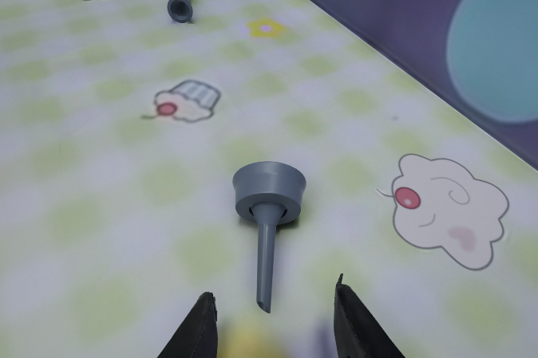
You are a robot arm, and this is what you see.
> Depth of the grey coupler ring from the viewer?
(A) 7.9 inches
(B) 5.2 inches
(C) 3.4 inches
B
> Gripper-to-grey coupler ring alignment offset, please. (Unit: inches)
0.1 inches left, then 0.6 inches up
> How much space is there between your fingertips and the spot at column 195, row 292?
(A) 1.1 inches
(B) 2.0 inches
B
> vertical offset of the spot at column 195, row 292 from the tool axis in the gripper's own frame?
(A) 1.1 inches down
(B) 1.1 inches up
A
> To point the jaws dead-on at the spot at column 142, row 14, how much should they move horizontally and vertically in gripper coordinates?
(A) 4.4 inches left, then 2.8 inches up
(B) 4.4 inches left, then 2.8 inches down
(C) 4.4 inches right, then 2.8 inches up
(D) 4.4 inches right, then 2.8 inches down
A
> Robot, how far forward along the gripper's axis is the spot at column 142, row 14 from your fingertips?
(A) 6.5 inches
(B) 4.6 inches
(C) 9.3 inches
C
